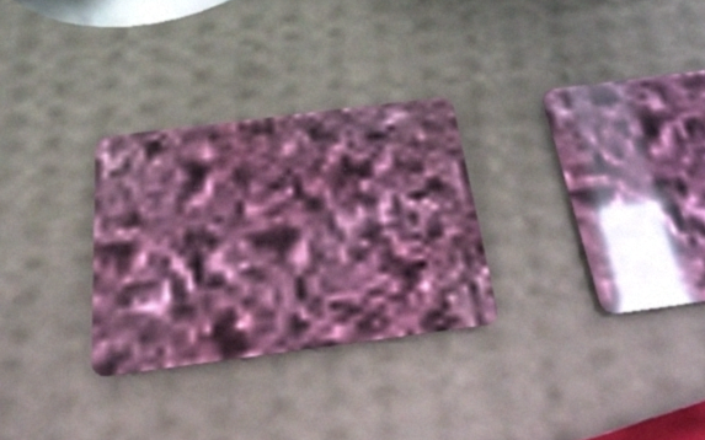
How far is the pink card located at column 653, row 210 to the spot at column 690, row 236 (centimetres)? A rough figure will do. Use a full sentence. Going straight from the pink card located at column 653, row 210 to the spot at column 690, row 236 covers 1 centimeter.
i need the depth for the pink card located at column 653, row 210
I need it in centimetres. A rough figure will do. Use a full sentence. From the lens, the pink card located at column 653, row 210 is about 18 centimeters away.
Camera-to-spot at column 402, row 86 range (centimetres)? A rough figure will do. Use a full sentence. From the viewpoint of this photo, the spot at column 402, row 86 is 20 centimeters away.
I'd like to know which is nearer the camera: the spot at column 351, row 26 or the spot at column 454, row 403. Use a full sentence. Depth-wise, of the spot at column 351, row 26 and the spot at column 454, row 403, the nearer is the spot at column 454, row 403.
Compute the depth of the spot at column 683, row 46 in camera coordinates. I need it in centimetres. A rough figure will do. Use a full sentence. The depth of the spot at column 683, row 46 is 21 centimeters.
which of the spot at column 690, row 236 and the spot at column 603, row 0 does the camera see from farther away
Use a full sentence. In this photo, of the spot at column 690, row 236 and the spot at column 603, row 0, the more distant one is the spot at column 603, row 0.
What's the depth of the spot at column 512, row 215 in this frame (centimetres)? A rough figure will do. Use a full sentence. The scene depth at the spot at column 512, row 215 is 19 centimeters.
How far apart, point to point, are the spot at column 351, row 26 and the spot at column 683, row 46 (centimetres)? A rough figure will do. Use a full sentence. The straight-line distance between the spot at column 351, row 26 and the spot at column 683, row 46 is 9 centimeters.
